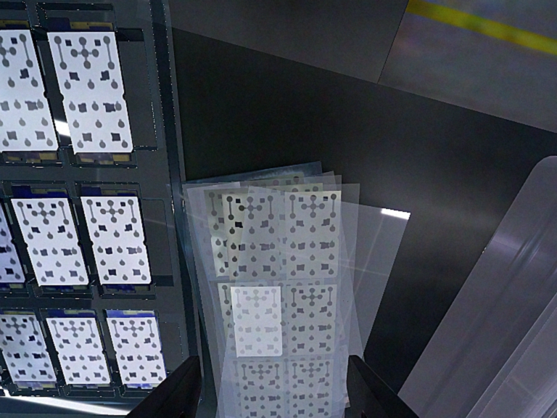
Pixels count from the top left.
Seen from the camera, the clear backing sheet at pixel column 275, row 322 lies at a depth of 8.2 inches.
In this image, the depth of the white dotted rectangle at pixel column 102, row 112 is roughly 6.6 inches.
In terms of distance to the camera, between the spot at column 378, row 198 and the spot at column 465, row 51 the larger belongs to the spot at column 465, row 51.
The additional distance from the camera to the spot at column 245, row 22, beyond the spot at column 393, row 167, is 14.5 inches.
From where the picture was taken, the spot at column 211, row 83 is about 6.9 inches away.
The picture puts the spot at column 270, row 107 at a depth of 7.0 inches.
The white dotted rectangle at pixel column 102, row 112 and the clear backing sheet at pixel column 275, row 322 are 8.4 inches apart.
The estimated distance from the spot at column 211, row 83 to the spot at column 273, row 128 is 2.2 inches.
